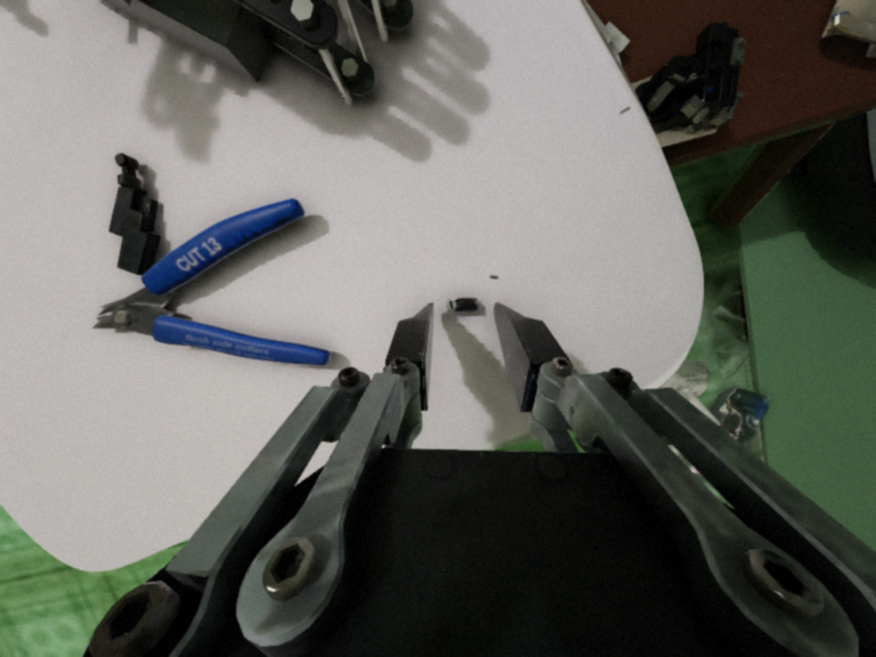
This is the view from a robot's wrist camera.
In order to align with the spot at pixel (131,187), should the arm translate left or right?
Left

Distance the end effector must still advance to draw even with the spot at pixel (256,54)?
About 1.7 inches

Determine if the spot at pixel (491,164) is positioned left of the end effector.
No

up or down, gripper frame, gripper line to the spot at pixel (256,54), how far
4.2 inches up

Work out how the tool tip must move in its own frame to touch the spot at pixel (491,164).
0.5 inches right; 2.5 inches up; 1.3 inches forward

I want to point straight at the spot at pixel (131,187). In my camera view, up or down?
Up

